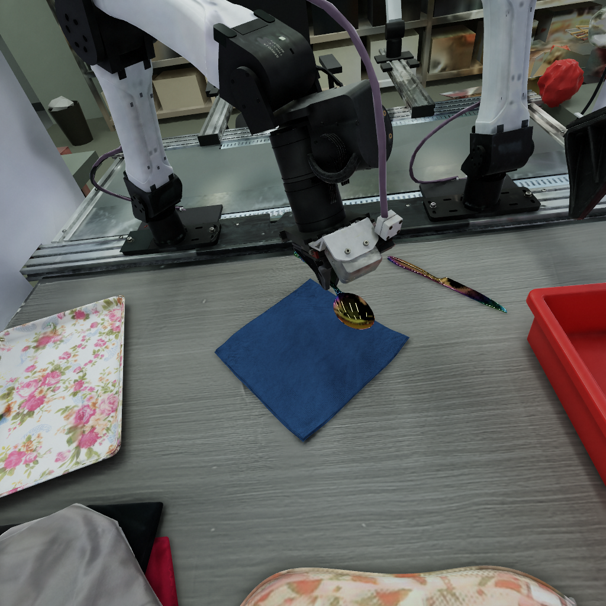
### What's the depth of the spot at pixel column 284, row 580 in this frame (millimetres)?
The spot at pixel column 284, row 580 sits about 324 millimetres away.

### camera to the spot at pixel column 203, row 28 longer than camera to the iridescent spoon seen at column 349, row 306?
no

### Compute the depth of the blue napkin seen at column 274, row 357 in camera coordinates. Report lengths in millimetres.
Close to 517 millimetres.

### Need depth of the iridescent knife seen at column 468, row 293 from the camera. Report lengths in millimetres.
About 553 millimetres from the camera.

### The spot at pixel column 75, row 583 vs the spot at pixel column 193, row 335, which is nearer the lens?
The spot at pixel column 75, row 583 is closer.

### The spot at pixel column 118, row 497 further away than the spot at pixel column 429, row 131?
no

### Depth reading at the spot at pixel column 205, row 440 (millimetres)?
Depth: 447 millimetres.

